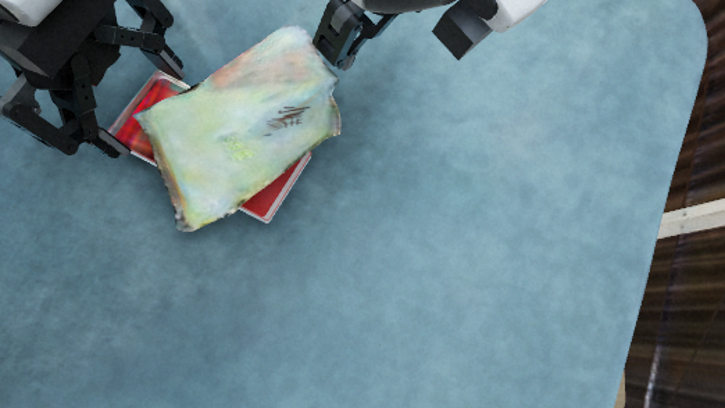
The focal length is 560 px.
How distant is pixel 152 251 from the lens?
0.490 m

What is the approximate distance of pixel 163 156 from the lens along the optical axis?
1.501ft

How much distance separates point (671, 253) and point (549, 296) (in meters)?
0.571

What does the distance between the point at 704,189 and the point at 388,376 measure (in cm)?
72.1

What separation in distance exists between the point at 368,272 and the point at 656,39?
452 mm

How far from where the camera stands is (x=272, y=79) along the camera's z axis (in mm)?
478

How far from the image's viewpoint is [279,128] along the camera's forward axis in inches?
18.75

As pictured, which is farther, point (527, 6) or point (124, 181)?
point (124, 181)

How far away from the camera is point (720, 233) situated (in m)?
0.889

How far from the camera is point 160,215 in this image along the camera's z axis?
19.56 inches

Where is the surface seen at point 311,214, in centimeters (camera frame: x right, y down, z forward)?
(-4.6, 0.9, 52.2)

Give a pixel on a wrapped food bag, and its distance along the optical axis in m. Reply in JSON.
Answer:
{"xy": [290, 92], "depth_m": 0.480}

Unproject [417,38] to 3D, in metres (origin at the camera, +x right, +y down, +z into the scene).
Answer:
(0.058, -0.176, 0.578)

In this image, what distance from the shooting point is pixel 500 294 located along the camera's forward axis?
544mm

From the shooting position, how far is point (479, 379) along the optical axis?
525 millimetres

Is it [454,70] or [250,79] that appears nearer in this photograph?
[250,79]

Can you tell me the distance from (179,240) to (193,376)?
113mm

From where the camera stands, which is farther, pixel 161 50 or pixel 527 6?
pixel 161 50
